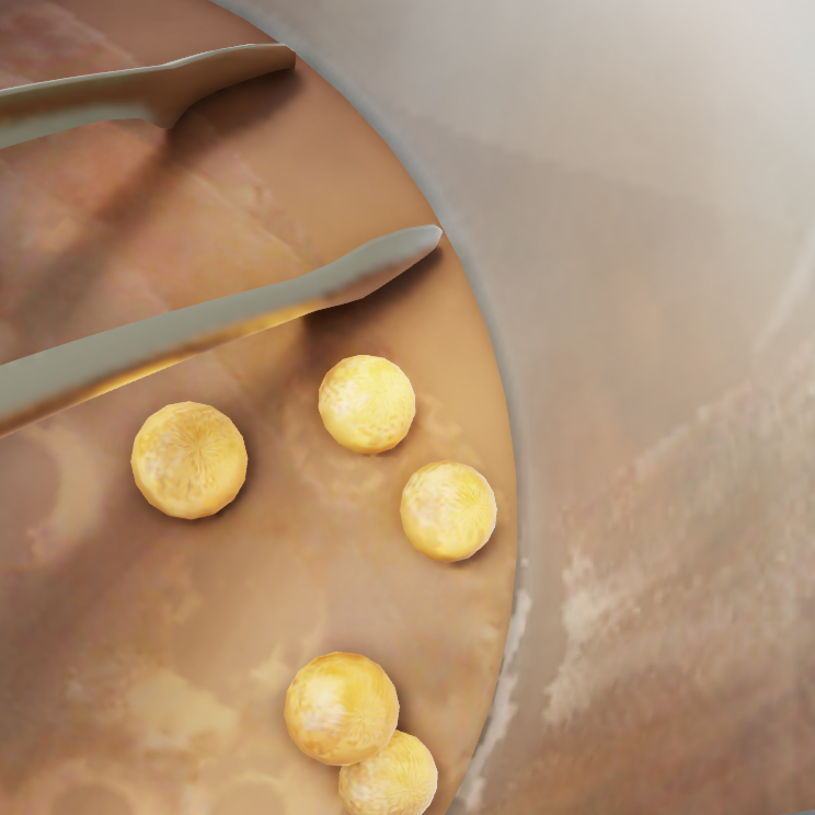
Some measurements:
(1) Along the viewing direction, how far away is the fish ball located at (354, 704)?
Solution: About 5.4 inches from the camera.
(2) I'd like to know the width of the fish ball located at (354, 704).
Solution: It's about 1.0 inches across.
